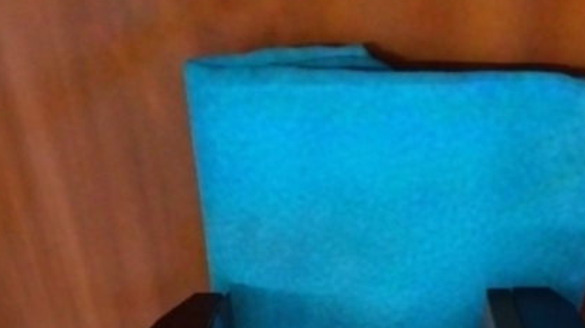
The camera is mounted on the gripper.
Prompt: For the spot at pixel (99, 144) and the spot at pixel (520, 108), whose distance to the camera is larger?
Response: spot at pixel (99, 144)

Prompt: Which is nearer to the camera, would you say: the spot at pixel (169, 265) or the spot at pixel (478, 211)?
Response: spot at pixel (478, 211)

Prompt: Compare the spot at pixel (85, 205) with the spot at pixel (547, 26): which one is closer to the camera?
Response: spot at pixel (547, 26)

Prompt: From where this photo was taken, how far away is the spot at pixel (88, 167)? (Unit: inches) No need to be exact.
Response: 6

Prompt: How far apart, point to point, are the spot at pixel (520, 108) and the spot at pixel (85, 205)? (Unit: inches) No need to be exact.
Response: 4

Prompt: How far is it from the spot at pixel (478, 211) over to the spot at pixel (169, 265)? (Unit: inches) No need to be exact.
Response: 3

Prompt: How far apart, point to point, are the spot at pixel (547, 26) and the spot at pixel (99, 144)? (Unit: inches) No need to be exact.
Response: 4

